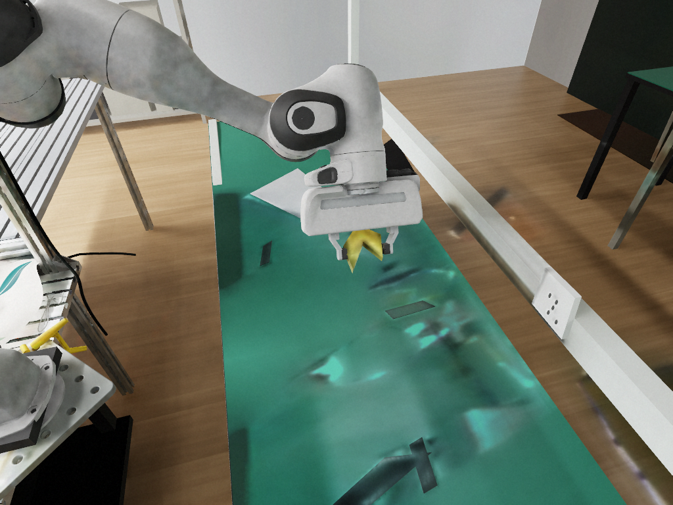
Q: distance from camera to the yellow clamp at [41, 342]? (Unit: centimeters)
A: 76 cm
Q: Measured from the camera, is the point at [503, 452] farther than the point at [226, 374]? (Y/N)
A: N
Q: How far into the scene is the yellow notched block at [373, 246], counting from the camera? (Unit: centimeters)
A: 68 cm
